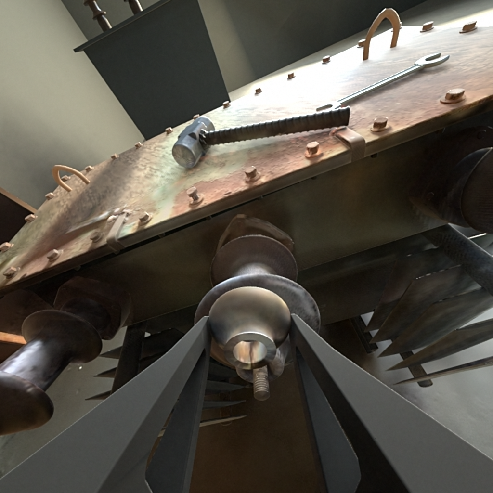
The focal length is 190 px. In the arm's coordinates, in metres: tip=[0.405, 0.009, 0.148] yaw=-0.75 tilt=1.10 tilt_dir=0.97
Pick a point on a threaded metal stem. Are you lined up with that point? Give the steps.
Threaded metal stem: at (261, 388)
Spot straight below the gripper: (278, 352)
Gap right in the image: about -0.014 m
Gap up in the image: about -0.024 m
Image right, in the arm's axes = (cos(yaw), sin(yaw)) = (cos(-0.75), sin(-0.75)) = (0.732, -0.682)
Image up, in the arm's axes = (-sin(yaw), cos(yaw)) = (0.682, 0.732)
Move = gap right * image right + gap up * image up = -0.014 * (0.732, -0.682) + (-0.024) * (0.682, 0.732) = (-0.027, -0.008) m
Target = tip + move = (0.405, 0.009) + (-0.027, -0.008) = (0.378, 0.001) m
Length of the move = sqrt((-0.027)^2 + (-0.008)^2) = 0.028 m
Lined up (within 0.02 m)? 0.028 >= 0.02, so no
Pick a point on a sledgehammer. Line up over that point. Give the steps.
Sledgehammer: at (191, 150)
Spot straight below the gripper: (278, 352)
Gap right in the image: about -0.105 m
Gap up in the image: about 0.319 m
Image right, in the arm's axes = (cos(yaw), sin(yaw)) = (cos(-0.75), sin(-0.75)) = (0.732, -0.682)
Image up, in the arm's axes = (-sin(yaw), cos(yaw)) = (0.682, 0.732)
Move = gap right * image right + gap up * image up = -0.105 * (0.732, -0.682) + 0.319 * (0.682, 0.732) = (0.141, 0.305) m
Target = tip + move = (0.405, 0.009) + (0.141, 0.305) = (0.546, 0.314) m
Length of the move = sqrt(0.141^2 + 0.305^2) = 0.336 m
Lined up before the move (within 0.02 m)? 0.336 >= 0.02, so no
